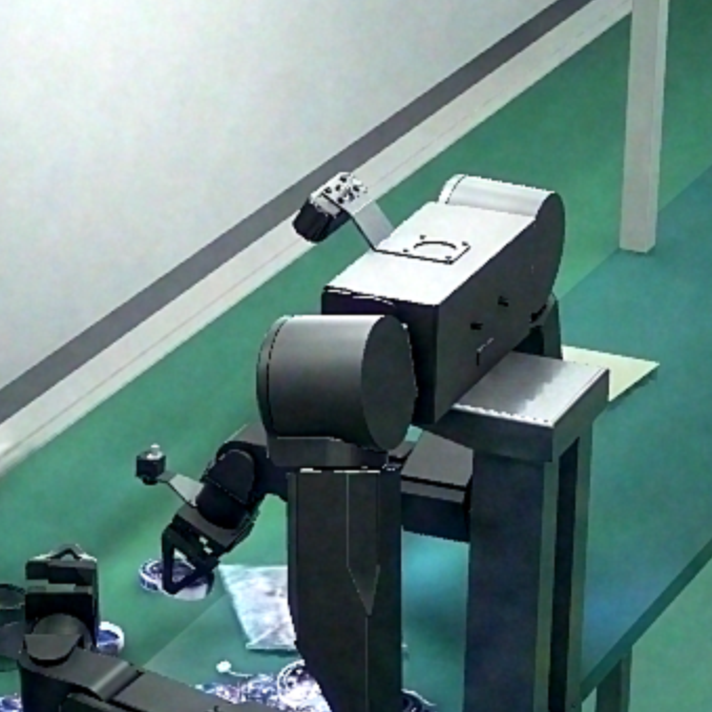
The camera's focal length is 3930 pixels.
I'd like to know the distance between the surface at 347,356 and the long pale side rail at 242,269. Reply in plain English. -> The distance of the surface at 347,356 from the long pale side rail at 242,269 is about 1.97 m.
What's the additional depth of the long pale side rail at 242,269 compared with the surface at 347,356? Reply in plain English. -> Along the depth axis, the long pale side rail at 242,269 lies beyond the surface at 347,356 by 1.96 m.
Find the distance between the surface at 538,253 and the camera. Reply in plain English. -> The estimated depth of the surface at 538,253 from the camera is 3.80 m.
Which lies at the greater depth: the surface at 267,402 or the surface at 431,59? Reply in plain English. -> From the camera's viewpoint, the farther of the surface at 267,402 and the surface at 431,59 is the surface at 431,59.
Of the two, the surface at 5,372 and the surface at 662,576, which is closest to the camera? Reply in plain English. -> Measured from the camera, the closer of the surface at 5,372 and the surface at 662,576 is the surface at 5,372.
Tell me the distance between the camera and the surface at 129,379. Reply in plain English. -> Measured from the camera, the surface at 129,379 is 5.01 m away.
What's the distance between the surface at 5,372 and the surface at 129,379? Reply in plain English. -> Measured point to point, the surface at 5,372 and the surface at 129,379 are 1.21 m apart.
